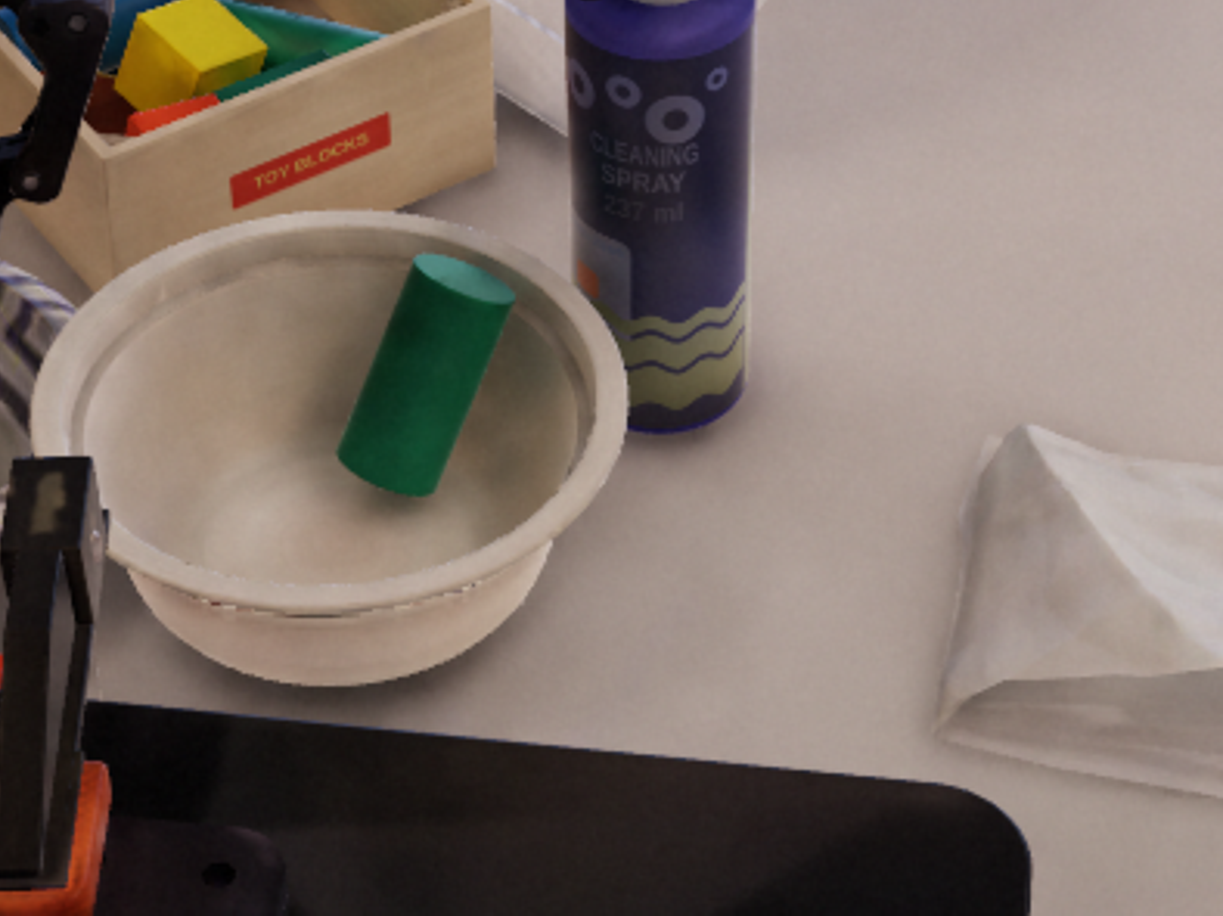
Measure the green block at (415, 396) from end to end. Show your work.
Actual span ≈ 6.5 cm
Endpoints: (379, 486), (470, 264)
Span in the image = √((470 - 379)² + (486 - 264)²) = 240 px
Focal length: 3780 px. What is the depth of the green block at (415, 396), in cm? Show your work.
Distance = focal length · actual span / span in the image = 3780 · 6.5 / 240 = 102.4 cm
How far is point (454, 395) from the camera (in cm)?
100.8
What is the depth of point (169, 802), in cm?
76.3
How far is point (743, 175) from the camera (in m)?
1.01
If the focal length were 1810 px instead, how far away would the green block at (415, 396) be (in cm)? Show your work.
Distance = focal length · actual span / span in the image = 1810 · 6.5 / 240 = 49.0 cm
